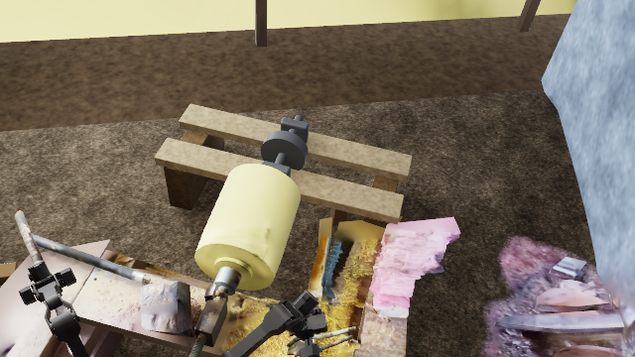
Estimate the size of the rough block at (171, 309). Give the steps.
Real size ≈ 17.9 cm
Opposite edges: (141, 311), (191, 308)
Apparent size = √((191 − 141)² + (311 − 308)²) = 50 px
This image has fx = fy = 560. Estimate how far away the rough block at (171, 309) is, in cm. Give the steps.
Depth = focal length × real size / apparent size = 560 × 17.9 / 50 = 200.5 cm
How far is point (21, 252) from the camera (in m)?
2.689
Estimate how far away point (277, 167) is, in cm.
255.8
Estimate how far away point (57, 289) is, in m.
1.881
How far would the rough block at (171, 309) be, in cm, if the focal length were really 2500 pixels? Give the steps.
Depth = focal length × real size / apparent size = 2500 × 17.9 / 50 = 895.0 cm
